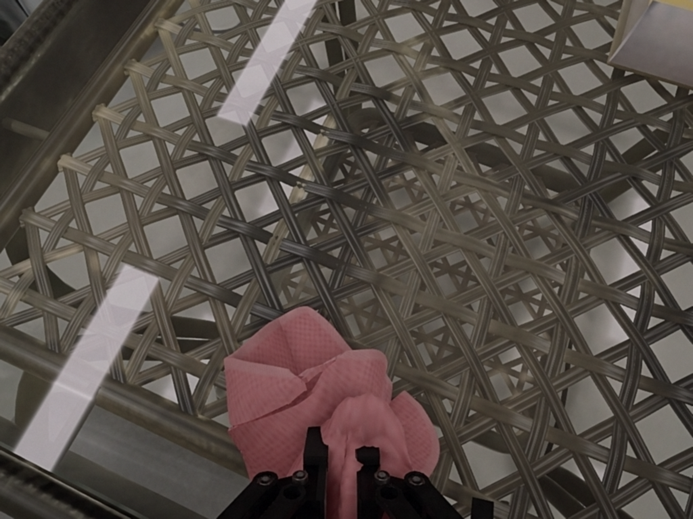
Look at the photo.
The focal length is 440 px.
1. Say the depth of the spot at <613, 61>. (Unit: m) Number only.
0.277
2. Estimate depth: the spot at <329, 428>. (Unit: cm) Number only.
15.0
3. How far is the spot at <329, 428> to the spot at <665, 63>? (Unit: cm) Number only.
28.5
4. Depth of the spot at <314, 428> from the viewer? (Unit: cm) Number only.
15.6
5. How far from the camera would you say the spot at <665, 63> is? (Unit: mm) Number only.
262
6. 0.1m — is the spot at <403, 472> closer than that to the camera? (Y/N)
N
